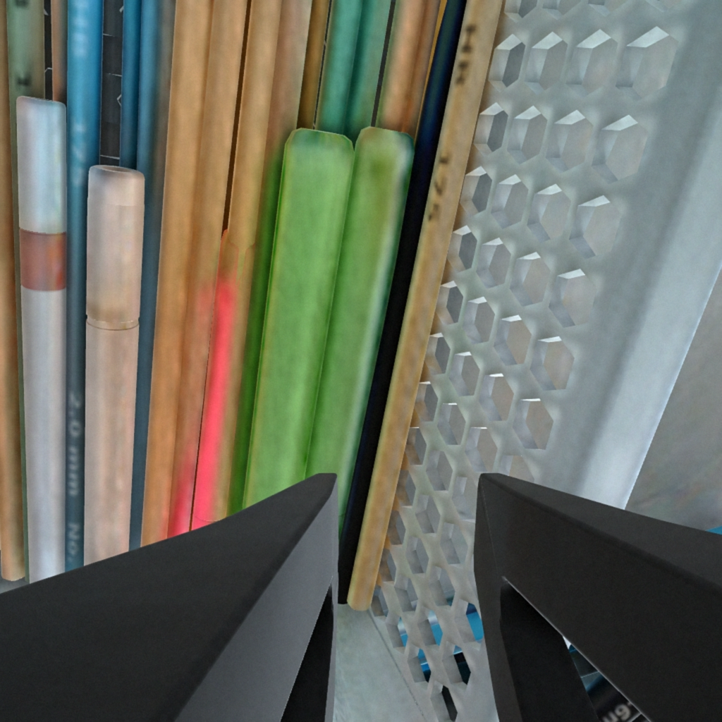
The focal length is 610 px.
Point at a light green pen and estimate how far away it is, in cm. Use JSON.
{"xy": [320, 215], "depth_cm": 14.3}
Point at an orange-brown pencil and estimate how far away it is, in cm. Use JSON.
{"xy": [173, 255], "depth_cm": 14.6}
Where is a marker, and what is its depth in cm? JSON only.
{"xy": [106, 265], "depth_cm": 13.9}
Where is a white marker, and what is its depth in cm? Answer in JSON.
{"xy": [45, 322], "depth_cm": 14.4}
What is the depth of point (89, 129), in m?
0.134
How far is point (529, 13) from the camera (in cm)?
12.6
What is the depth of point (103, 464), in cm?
15.8
